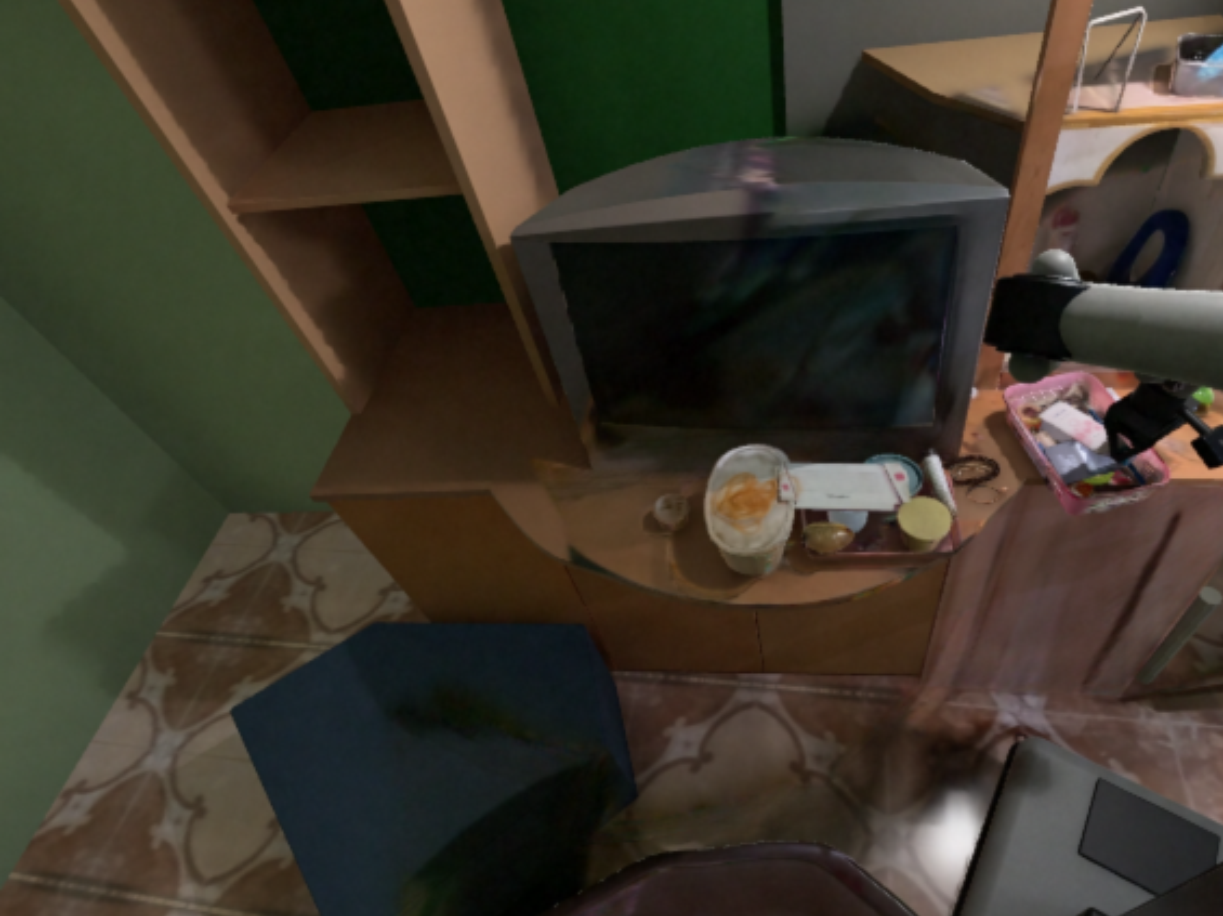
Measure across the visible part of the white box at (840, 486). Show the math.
True size ≈ 18.2 cm
Edges: (779, 485), (908, 488)
Size in pixels = √((908 - 779)² + (488 - 485)²) = 129 px
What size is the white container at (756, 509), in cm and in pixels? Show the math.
True size ≈ 20.1 cm
Edges: (748, 444), (748, 573)
Size in pixels = 573 - 444 = 129 px
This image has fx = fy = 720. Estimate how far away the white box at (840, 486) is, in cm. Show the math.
Depth = focal length × true size / size in pixels = 720 × 18.2 / 129 = 101.6 cm
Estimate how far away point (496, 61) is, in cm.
109.8
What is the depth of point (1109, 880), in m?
1.245
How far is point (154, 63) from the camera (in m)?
0.969
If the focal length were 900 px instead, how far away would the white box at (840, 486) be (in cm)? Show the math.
Depth = focal length × true size / size in pixels = 900 × 18.2 / 129 = 127.0 cm
